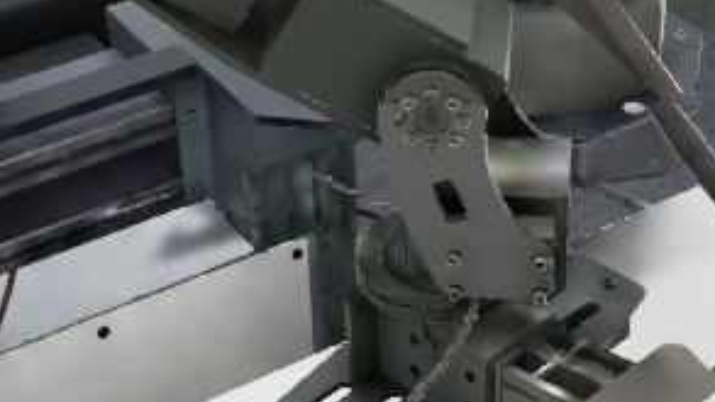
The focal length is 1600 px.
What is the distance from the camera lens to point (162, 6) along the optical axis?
425mm

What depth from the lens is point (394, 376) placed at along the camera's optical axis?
0.50 m

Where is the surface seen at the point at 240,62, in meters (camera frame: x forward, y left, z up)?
(0.425, 0.031, 0.037)

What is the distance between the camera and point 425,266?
0.47 metres

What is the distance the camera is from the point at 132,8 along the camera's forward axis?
944 mm

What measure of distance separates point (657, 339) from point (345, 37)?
474mm

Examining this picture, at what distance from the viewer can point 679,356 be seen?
0.45 meters

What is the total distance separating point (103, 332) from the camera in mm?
984

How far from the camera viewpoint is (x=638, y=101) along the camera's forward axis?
82.6 centimetres

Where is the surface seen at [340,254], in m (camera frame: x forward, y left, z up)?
(1.082, 0.012, -0.036)

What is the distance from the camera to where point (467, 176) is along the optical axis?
0.43m

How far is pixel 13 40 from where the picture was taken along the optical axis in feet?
3.53

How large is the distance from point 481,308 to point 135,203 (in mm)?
482

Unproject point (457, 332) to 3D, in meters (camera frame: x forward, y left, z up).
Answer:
(0.471, -0.029, -0.039)
